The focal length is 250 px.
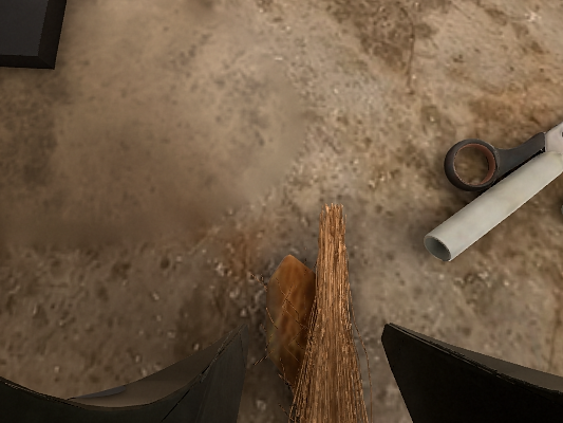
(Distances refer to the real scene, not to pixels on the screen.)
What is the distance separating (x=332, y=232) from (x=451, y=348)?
60 mm

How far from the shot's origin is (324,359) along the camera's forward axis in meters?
0.106

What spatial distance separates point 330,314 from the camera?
113mm

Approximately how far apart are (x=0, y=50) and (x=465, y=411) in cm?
26.0

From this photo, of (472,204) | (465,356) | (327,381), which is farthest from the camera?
(472,204)

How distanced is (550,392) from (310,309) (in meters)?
0.085

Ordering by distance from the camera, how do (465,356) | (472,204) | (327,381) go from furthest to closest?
(472,204) > (327,381) > (465,356)

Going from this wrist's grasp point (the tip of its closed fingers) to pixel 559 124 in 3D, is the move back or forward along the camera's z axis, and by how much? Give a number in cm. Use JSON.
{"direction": "forward", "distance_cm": 3.0}

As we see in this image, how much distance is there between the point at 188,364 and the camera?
65 millimetres

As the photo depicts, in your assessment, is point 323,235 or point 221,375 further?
point 323,235

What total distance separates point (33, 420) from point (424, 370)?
0.099 meters

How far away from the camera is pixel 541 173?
0.127 metres

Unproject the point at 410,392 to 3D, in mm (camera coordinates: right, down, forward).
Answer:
(48, 66, 92)

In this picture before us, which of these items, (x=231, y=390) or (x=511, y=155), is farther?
(x=511, y=155)

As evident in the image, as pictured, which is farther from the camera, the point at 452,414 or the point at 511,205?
the point at 511,205

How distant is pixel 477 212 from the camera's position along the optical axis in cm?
12.1

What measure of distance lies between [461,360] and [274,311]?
0.245ft

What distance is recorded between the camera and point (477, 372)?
61 millimetres

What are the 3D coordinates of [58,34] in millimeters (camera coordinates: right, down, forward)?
(-134, -106, 157)

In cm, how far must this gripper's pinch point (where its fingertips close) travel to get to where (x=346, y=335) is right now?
1.6

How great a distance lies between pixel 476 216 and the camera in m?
0.120

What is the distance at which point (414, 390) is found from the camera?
0.090 metres

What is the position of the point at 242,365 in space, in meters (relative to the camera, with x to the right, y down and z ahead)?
(-0.015, 0.061, 0.101)

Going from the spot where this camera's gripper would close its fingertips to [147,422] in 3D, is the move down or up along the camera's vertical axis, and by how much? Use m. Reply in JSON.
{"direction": "up", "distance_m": 0.018}

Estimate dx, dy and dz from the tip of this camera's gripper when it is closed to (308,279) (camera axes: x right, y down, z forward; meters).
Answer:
(-0.002, -0.015, 0.010)

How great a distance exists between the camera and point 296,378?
118mm
